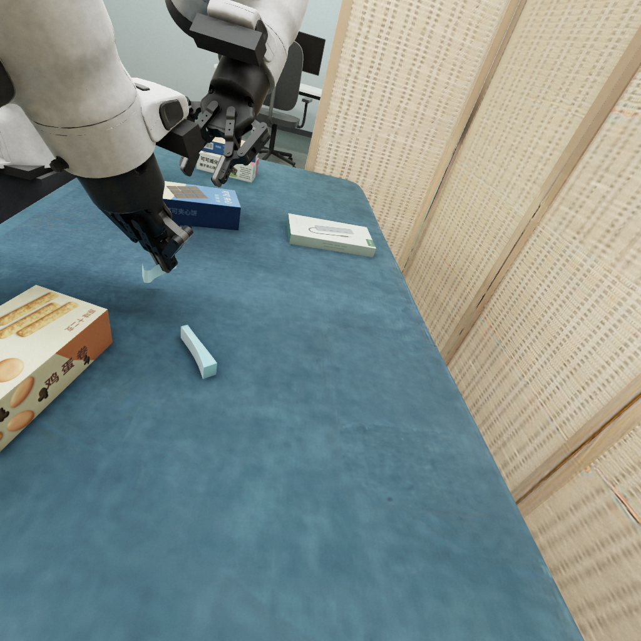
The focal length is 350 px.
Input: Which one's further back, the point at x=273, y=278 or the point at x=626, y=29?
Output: The point at x=626, y=29.
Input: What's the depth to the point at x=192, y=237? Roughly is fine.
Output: 67 centimetres.
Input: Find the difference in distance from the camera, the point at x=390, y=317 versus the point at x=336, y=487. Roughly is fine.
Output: 27 centimetres.
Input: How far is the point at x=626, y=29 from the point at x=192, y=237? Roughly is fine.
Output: 99 centimetres.
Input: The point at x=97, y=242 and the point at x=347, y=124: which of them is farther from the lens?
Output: The point at x=347, y=124.
